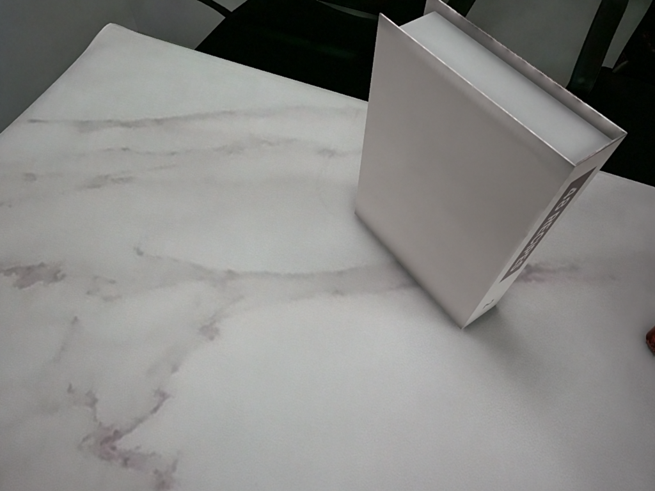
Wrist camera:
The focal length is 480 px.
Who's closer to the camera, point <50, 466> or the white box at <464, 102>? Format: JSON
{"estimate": "white box at <464, 102>"}
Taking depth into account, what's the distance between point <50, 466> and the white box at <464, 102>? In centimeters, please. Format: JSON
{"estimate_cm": 38.4}
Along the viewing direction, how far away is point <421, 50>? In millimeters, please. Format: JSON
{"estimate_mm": 285}
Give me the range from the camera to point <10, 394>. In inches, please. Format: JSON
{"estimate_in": 15.1}
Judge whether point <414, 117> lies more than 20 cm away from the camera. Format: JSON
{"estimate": true}
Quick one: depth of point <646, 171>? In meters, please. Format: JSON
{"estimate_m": 0.895}
